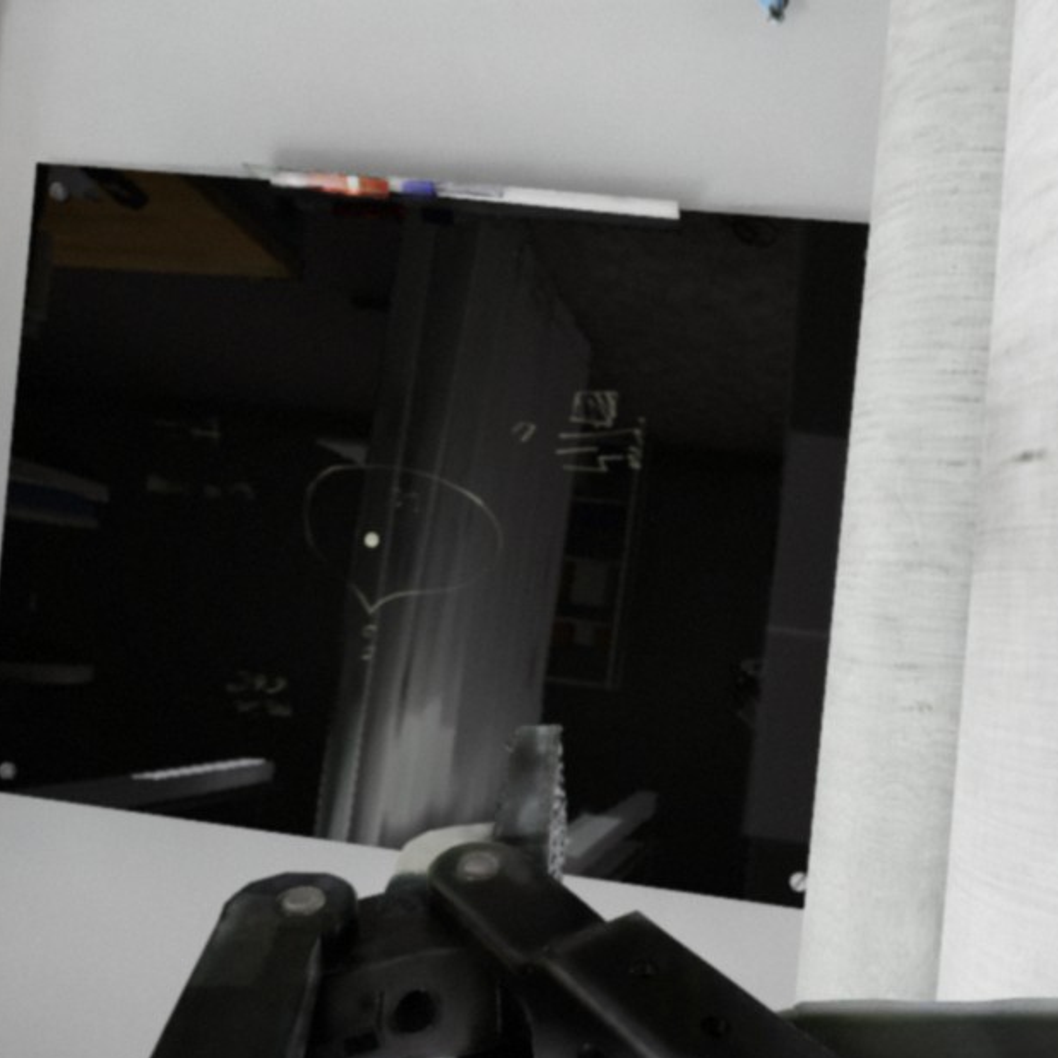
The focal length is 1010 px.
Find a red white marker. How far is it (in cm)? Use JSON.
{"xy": [315, 182], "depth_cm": 134.1}
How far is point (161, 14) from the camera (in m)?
1.45
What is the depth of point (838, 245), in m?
1.30
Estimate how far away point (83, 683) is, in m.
1.43
